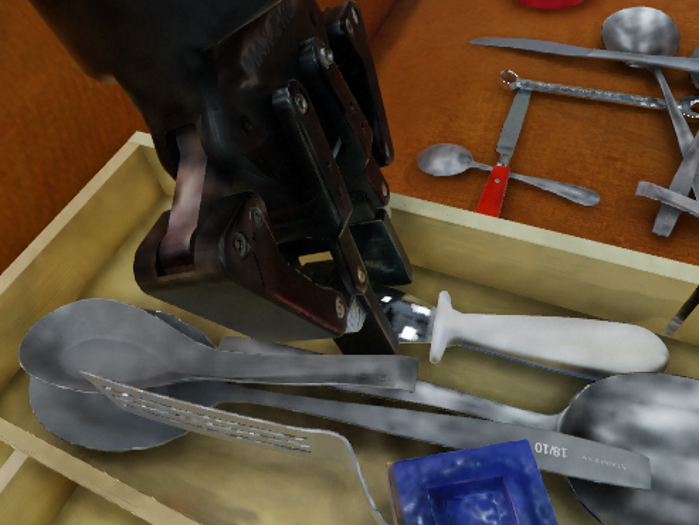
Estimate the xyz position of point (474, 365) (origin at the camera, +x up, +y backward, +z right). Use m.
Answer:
(-0.043, -0.212, 0.050)

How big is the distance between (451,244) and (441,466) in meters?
0.105

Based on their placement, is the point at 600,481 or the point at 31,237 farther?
the point at 31,237

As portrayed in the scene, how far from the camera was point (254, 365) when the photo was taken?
0.197 meters

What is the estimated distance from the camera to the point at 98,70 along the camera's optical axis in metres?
0.121

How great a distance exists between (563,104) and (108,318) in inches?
16.67

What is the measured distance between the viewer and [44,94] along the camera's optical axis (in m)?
0.266

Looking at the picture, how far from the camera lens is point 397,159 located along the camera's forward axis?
464 mm

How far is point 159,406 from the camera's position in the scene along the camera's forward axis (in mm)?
172

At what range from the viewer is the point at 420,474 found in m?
0.143

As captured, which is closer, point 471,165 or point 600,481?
point 600,481

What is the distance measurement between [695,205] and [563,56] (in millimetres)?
210

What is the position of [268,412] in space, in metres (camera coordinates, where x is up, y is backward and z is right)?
(-0.062, -0.206, -0.033)

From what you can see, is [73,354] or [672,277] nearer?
[672,277]

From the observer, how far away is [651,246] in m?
0.385

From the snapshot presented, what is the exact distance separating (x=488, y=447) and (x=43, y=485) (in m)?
0.154

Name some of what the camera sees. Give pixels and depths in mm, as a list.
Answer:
- silver spoon [108,346]: 217 mm
- white handled utensil [543,341]: 201 mm

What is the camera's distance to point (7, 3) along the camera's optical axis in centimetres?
25.5
